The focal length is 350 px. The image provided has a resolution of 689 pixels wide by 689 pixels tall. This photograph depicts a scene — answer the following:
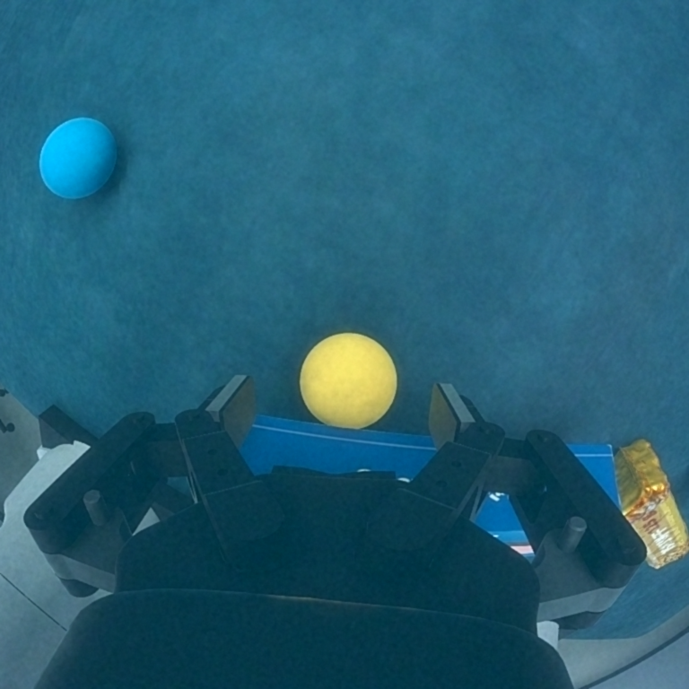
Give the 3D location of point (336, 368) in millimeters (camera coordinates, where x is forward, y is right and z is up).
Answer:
(159, -3, -11)

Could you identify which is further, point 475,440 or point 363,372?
point 363,372

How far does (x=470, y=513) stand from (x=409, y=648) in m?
0.07

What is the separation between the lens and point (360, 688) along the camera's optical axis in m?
0.02

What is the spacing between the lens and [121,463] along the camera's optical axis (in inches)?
3.09

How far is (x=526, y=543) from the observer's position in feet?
0.51

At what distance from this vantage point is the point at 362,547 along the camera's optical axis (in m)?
0.06

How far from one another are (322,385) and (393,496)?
0.329ft

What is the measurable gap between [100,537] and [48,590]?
0.697 feet

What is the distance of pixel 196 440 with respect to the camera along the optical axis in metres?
0.08

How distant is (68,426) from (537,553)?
0.35 metres

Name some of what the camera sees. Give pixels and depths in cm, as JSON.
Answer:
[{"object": "yellow ball", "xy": [365, 387], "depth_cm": 15.8}, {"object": "small blue ball", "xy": [84, 169], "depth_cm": 14.0}]

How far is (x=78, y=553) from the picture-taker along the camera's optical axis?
0.05 metres

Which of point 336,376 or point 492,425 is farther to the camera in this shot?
point 336,376

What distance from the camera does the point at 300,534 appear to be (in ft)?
0.20

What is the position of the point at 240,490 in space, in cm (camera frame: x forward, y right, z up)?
(6.2, -2.0, -2.8)

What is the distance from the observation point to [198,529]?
60mm

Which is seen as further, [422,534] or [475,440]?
[475,440]
